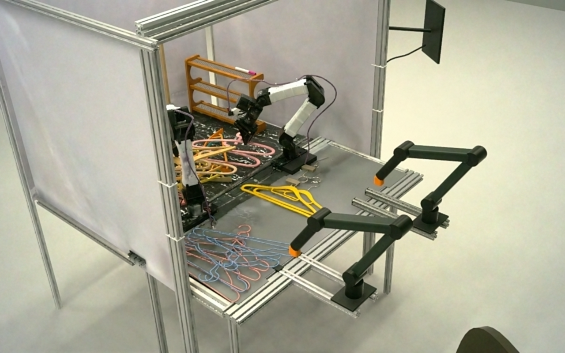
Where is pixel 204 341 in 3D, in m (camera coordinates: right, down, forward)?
(-0.383, 0.810, 3.193)

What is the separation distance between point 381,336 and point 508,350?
62.81 inches

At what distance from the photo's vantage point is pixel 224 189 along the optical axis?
295.6 cm

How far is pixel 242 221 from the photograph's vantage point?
2.742 meters

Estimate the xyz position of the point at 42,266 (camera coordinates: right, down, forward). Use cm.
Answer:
(-137.1, 51.3, 371.5)

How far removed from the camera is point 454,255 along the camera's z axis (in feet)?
12.143

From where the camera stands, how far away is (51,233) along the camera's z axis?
13.065 ft

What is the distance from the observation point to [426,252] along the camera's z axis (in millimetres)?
3731

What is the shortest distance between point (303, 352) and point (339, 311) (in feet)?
1.098

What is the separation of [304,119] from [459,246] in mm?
1375

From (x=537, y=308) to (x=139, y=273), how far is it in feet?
7.002

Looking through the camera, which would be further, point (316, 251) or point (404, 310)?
point (404, 310)

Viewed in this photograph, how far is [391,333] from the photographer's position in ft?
10.511

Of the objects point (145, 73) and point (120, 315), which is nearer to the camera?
point (145, 73)

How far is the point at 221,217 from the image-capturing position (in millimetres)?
2768

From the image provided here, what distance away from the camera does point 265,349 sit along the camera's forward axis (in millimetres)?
3137

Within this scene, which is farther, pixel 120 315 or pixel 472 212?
pixel 472 212
